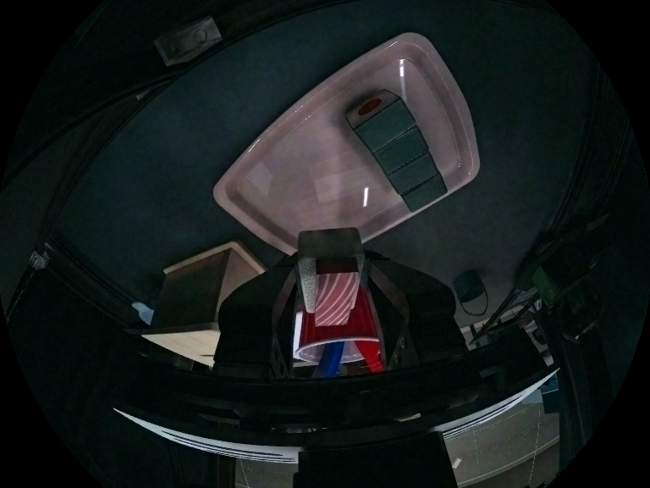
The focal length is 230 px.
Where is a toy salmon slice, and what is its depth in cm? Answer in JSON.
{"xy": [345, 273], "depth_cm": 12.1}
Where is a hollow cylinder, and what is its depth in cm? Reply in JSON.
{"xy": [470, 286], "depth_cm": 31.1}
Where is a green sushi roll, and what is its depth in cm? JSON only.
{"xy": [388, 110], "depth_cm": 11.5}
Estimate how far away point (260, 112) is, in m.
0.145
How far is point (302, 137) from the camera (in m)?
0.162
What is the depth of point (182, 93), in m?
0.122
